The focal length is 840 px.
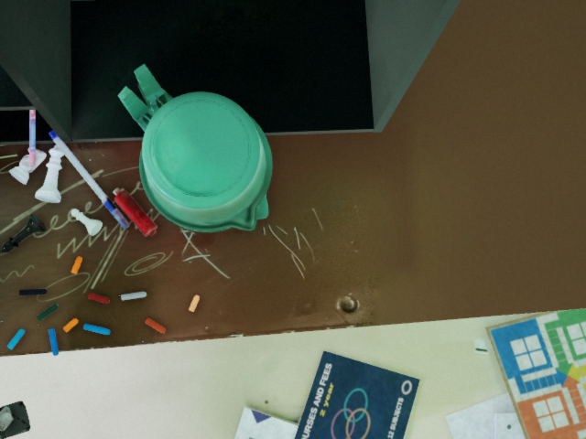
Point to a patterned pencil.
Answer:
(32, 135)

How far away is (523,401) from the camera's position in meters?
1.970

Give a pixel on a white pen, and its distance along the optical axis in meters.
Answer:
(108,205), 0.962 meters

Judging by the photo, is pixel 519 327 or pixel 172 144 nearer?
pixel 172 144

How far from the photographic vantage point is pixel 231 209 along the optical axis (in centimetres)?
85.9

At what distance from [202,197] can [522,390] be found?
139.9 centimetres

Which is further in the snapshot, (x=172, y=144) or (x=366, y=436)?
(x=366, y=436)

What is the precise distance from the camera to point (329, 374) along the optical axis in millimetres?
1986

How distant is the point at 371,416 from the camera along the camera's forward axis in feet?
6.489

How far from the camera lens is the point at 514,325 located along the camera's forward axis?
1999 millimetres

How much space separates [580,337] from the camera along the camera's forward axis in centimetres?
200.3

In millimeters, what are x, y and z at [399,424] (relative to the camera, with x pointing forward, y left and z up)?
(1980, -250, -482)

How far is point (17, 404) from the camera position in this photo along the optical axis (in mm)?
705

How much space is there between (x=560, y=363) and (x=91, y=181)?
54.91 inches

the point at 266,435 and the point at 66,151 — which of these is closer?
the point at 66,151

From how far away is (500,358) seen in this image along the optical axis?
1.984 m

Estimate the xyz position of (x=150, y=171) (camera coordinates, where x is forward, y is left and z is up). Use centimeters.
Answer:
(79.5, 13.4, 4.5)

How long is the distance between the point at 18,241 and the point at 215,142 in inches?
11.68

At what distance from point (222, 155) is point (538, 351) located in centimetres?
140.8
